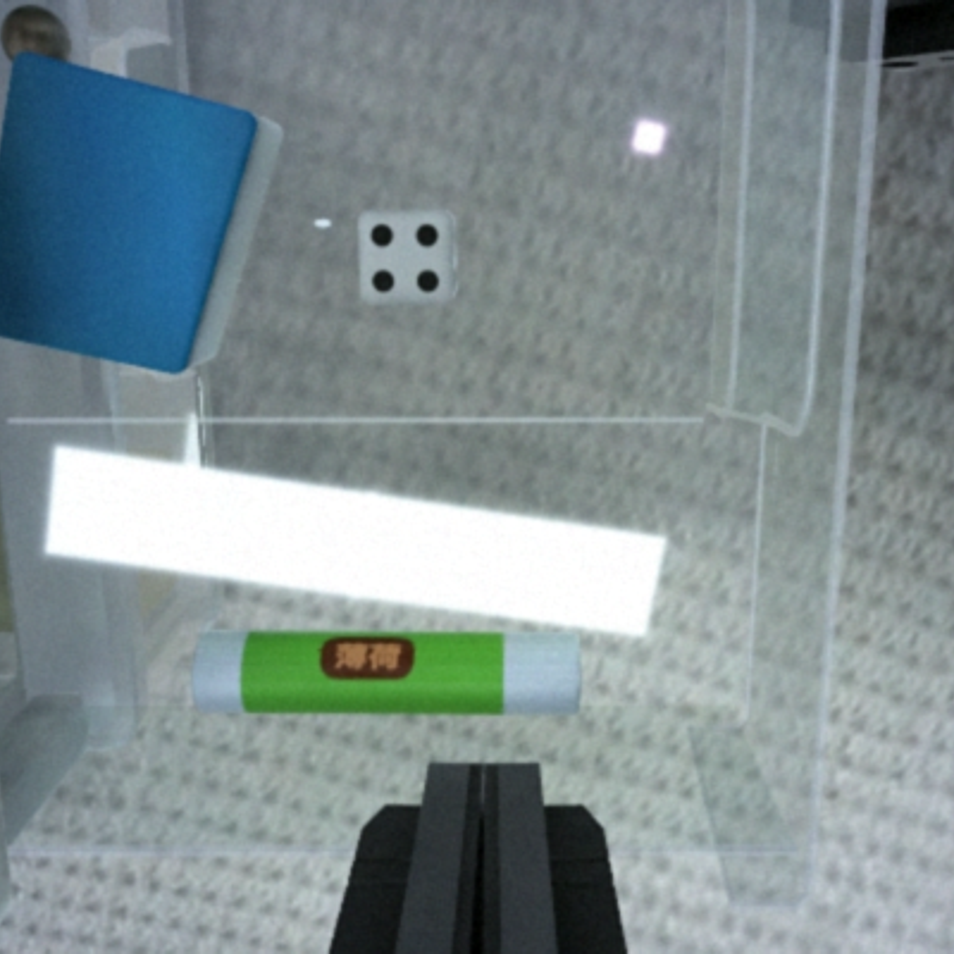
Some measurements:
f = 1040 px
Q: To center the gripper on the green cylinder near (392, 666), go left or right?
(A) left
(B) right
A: A
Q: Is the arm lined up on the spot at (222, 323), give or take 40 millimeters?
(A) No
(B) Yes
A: A
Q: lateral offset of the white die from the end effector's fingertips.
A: 12 millimeters to the left
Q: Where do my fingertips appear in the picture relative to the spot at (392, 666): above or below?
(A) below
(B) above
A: A
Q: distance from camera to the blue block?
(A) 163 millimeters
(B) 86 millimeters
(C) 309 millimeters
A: A
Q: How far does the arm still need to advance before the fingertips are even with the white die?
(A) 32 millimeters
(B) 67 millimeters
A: B
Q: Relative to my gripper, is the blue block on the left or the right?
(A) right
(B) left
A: B
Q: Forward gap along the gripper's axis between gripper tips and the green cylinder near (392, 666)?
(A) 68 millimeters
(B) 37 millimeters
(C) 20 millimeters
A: A
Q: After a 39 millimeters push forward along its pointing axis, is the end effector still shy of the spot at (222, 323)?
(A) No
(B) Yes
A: B
